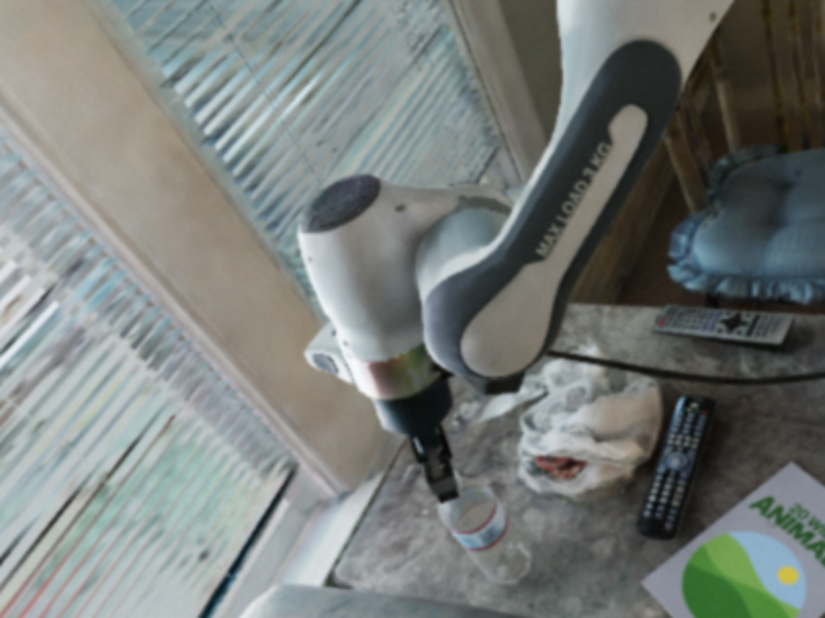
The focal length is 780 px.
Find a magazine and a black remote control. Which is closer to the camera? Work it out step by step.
Magazine: pixel (735, 590), depth: about 84.2 cm
Black remote control: pixel (668, 467), depth: about 93.8 cm
Depths: 84.2 < 93.8
Answer: magazine
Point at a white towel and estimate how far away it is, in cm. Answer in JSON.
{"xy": [578, 459], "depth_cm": 97.5}
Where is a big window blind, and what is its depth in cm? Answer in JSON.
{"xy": [246, 537], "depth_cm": 105.5}
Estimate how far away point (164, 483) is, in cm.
94.4
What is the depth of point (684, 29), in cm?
48.7
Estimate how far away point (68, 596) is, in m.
0.851
